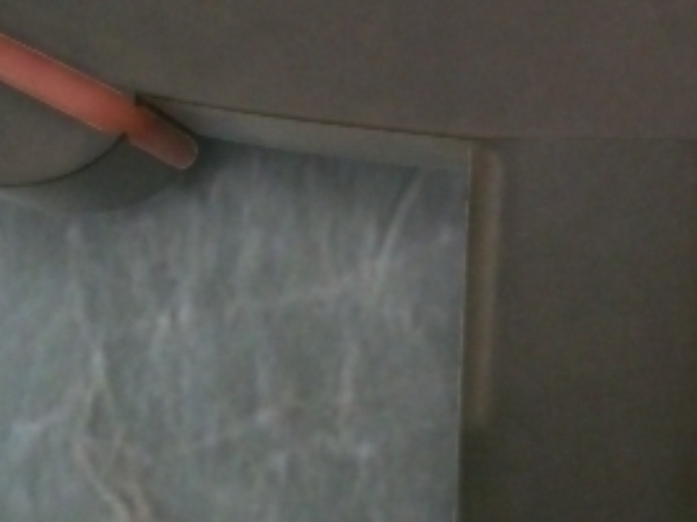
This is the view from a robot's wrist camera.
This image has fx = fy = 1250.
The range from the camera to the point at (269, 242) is 4 in.
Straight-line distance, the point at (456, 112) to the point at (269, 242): 1 in.
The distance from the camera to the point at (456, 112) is 3 in.
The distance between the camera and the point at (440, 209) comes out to 4 in.
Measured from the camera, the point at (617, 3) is 3 in away.
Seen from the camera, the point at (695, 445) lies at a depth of 3 in.
